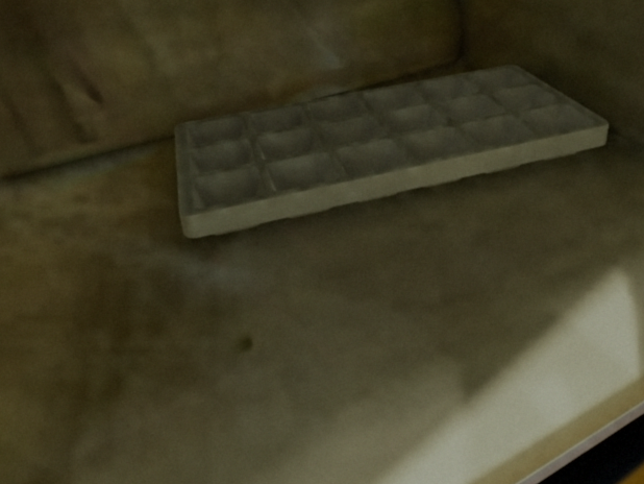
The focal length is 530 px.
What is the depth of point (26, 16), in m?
0.32
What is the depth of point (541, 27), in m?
0.38
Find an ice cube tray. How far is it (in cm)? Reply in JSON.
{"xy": [491, 104], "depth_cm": 35.3}
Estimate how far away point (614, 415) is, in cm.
20.6
